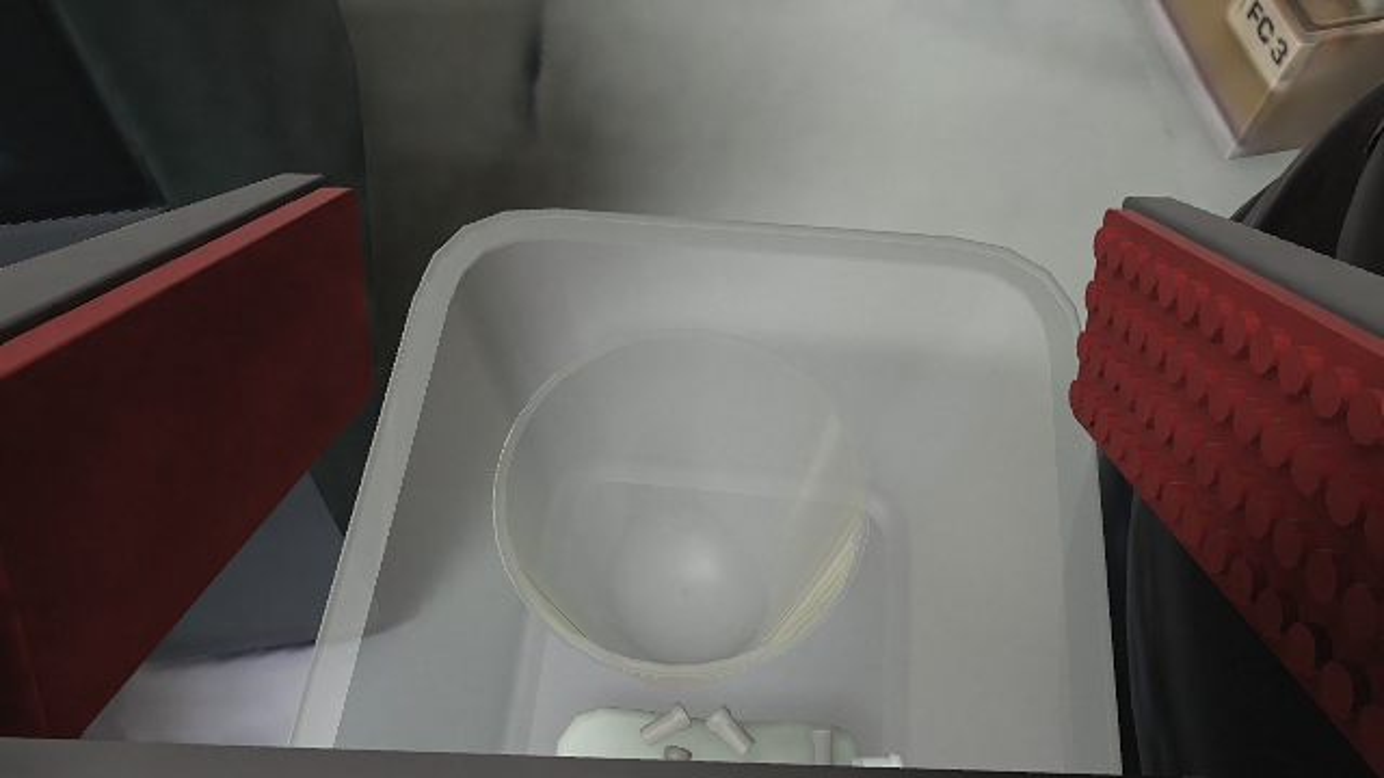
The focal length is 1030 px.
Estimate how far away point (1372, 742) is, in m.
0.056
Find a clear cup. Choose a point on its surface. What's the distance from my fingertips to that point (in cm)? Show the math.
Where the fingertips would meet: at (720, 285), depth ~ 11.0 cm
Clear cup: at (751, 543), depth ~ 24.0 cm
Forward = object depth - fingertip depth = 24.0 - 11.0 = 13.0 cm
Right of the fingertips ~ 1.1 cm
Down from the fingertips ~ 4.7 cm
Straight-line distance = sqrt(forward**2 + right**2 + down**2) = sqrt(13.0**2 + 1.1**2 + 4.7**2) = 13.9 cm
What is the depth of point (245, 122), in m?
0.178
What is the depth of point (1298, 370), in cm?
6.4
